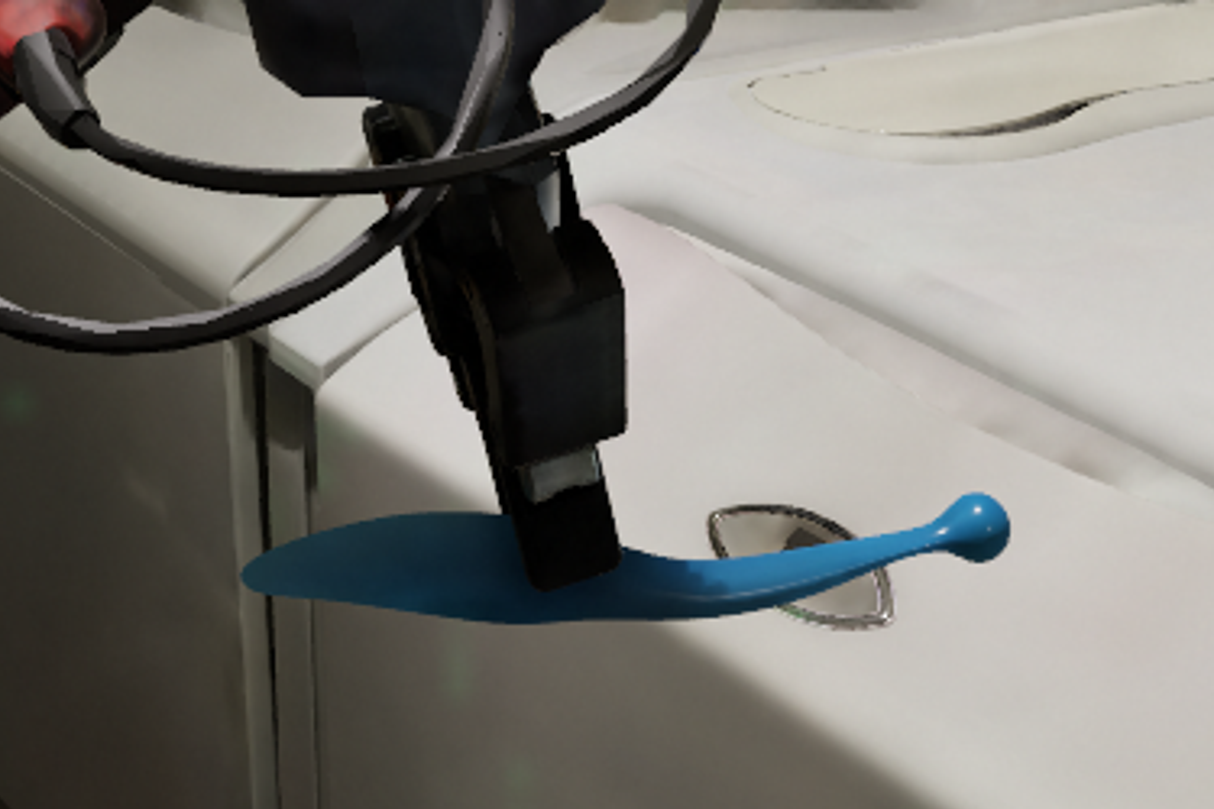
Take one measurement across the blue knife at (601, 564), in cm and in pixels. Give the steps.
Actual size: about 17.6 cm
Edge pixels: (240, 577), (1003, 550)
Size in pixels = sqrt((1003 - 240)^2 + (577 - 550)^2) = 763 px
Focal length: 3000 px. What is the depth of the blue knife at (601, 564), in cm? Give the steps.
Depth = focal length * actual size / size in pixels = 3000 * 17.6 / 763 = 69.2 cm
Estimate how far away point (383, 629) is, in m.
1.186
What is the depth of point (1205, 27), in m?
1.348
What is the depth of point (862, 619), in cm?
94.6
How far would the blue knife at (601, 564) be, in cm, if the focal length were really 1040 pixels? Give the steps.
Depth = focal length * actual size / size in pixels = 1040 * 17.6 / 763 = 24.0 cm
